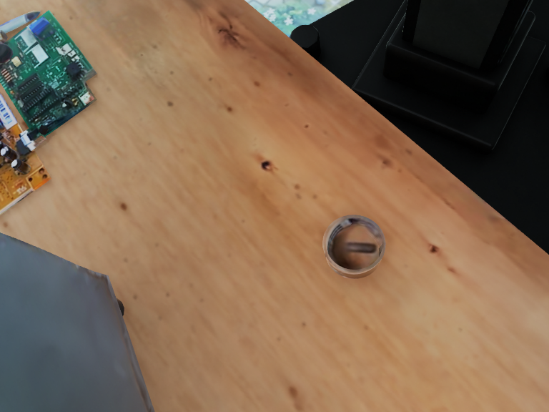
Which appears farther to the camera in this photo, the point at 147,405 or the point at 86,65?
the point at 86,65

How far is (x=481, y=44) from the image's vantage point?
2.047 feet

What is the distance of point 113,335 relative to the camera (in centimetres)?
29.2

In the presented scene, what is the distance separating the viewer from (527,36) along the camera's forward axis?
762mm

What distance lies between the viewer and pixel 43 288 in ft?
0.739

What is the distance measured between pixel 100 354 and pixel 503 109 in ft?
2.291

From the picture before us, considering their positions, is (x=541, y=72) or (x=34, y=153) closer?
(x=34, y=153)

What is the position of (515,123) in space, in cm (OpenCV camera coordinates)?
(39.3, -13.5, 74.8)

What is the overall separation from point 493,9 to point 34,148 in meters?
0.542

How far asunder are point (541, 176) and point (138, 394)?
678mm

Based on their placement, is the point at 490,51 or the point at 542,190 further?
the point at 542,190

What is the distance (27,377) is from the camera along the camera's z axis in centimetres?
17.9

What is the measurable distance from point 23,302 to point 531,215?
2.314 ft

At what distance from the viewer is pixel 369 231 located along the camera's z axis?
1.096 feet

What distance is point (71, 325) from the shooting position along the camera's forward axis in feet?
0.783

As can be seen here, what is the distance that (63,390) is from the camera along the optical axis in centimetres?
20.1

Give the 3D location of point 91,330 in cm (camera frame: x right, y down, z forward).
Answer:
(-10.4, 7.1, 26.2)
